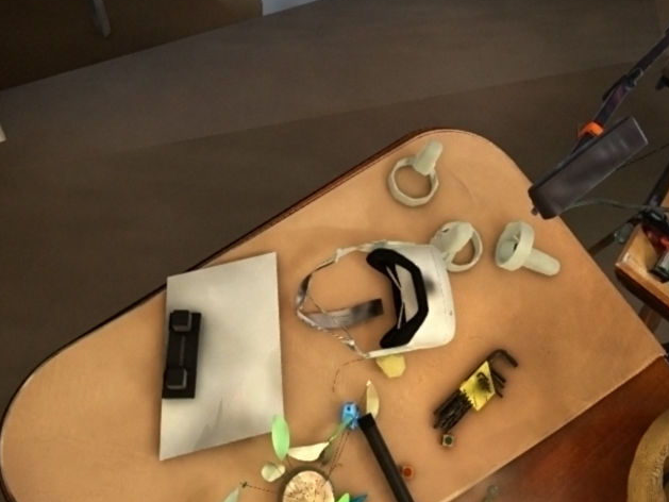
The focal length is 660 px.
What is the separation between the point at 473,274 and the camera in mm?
1225

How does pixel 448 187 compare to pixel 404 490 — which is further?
pixel 448 187

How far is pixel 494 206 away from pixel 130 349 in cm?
70.5

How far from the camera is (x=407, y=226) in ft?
4.053

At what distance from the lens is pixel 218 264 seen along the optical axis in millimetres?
1163

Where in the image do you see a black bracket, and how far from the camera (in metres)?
(177, 348), 1.078 metres

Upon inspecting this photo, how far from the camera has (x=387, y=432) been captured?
1117 mm

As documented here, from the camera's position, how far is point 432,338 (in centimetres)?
108.7

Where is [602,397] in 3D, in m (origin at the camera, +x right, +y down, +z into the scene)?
(0.497, 0.272, 1.188)

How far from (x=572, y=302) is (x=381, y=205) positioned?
0.414 meters

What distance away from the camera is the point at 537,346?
1.201 m

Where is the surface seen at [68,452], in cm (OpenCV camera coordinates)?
(-39.5, 30.2, 104.5)

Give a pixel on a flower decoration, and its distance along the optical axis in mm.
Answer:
(297, 496), 1017 mm

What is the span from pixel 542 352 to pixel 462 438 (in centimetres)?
22.4

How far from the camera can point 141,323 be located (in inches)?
43.91

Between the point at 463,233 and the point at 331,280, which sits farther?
the point at 331,280

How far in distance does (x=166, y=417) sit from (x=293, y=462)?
0.691 feet

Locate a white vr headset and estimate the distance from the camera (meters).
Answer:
(423, 264), 1.119 meters

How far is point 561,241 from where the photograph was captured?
127.3 centimetres
